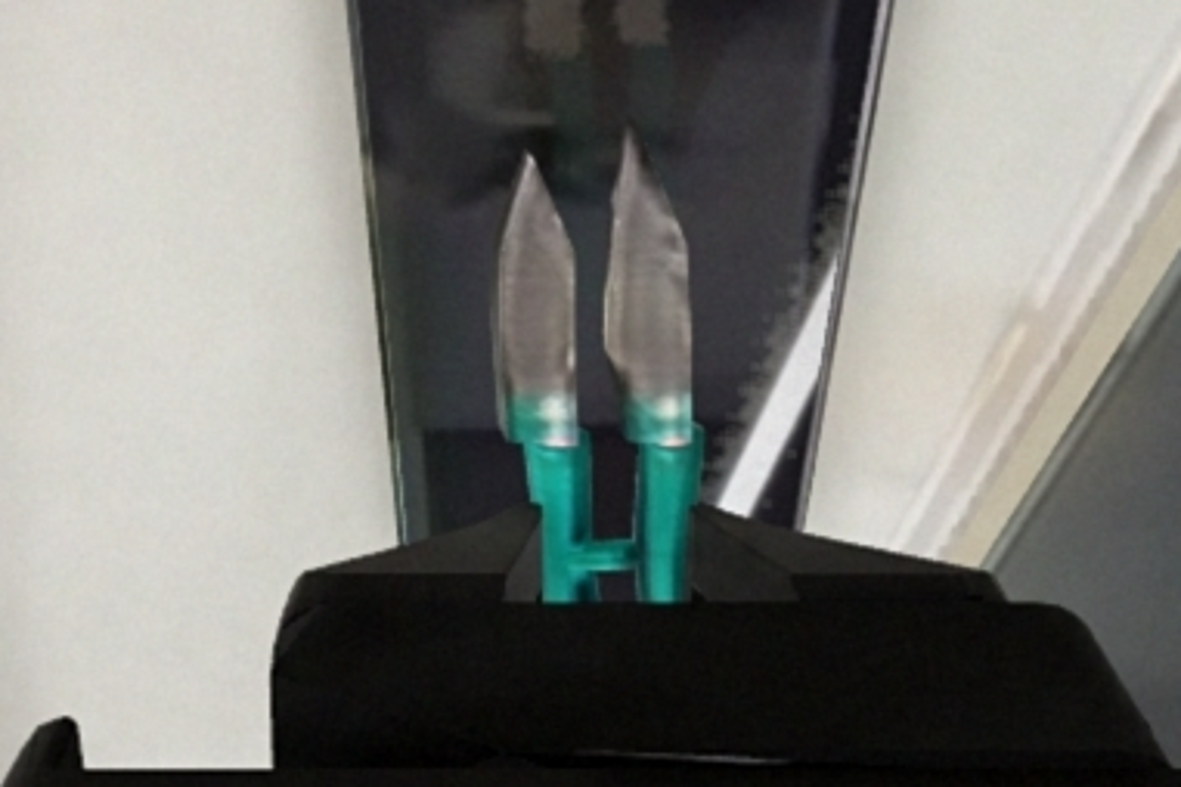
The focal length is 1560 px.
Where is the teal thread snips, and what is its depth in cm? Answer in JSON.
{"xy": [636, 202], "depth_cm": 17.3}
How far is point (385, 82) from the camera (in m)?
0.221
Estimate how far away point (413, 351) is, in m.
0.256
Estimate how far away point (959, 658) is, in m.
0.127
